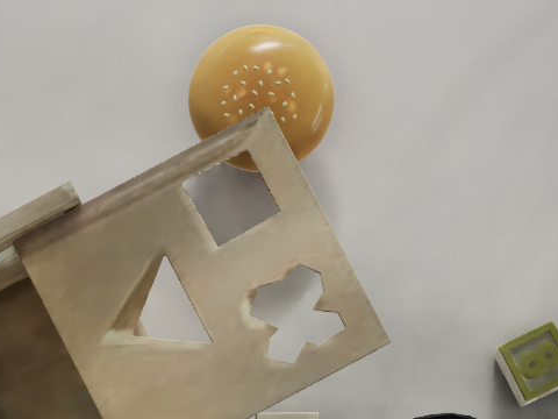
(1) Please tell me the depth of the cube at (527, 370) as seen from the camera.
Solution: about 1.41 metres
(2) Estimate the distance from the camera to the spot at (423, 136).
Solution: about 1.45 metres
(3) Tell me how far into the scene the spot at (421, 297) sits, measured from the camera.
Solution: about 1.44 metres
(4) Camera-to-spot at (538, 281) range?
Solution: about 1.44 metres
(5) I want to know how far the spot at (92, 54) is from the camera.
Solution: about 1.46 metres
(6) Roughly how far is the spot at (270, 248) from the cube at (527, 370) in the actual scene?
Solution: about 0.17 metres
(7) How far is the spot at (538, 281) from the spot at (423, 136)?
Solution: about 0.09 metres
